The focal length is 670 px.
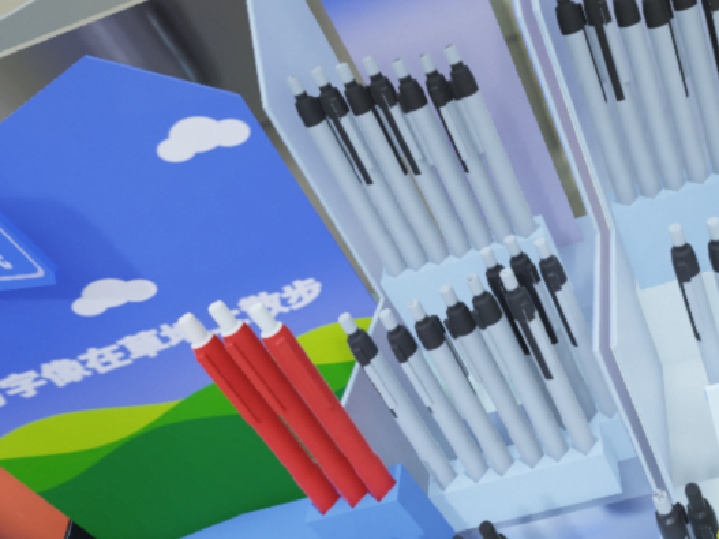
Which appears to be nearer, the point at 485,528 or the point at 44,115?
the point at 485,528

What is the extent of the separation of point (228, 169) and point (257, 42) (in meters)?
0.059

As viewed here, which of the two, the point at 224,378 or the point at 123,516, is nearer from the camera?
the point at 224,378

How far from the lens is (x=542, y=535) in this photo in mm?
370

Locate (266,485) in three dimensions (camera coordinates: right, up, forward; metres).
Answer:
(-0.050, -0.131, 0.466)

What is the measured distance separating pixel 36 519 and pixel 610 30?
544mm

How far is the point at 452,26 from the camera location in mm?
326

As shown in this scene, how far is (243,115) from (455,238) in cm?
11.9

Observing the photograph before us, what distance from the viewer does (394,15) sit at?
328 mm

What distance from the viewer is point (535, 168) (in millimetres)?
371

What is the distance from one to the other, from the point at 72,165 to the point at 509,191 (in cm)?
19.5

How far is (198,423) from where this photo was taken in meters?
0.432

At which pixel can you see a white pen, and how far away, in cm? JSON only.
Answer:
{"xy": [449, 358], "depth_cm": 31.3}

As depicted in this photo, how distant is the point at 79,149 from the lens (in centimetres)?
32.5

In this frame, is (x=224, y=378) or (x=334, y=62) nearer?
(x=224, y=378)

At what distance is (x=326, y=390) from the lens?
0.970ft

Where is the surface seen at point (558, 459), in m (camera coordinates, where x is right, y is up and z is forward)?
(0.102, -0.095, 0.338)

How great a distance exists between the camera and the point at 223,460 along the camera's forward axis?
45.1 centimetres
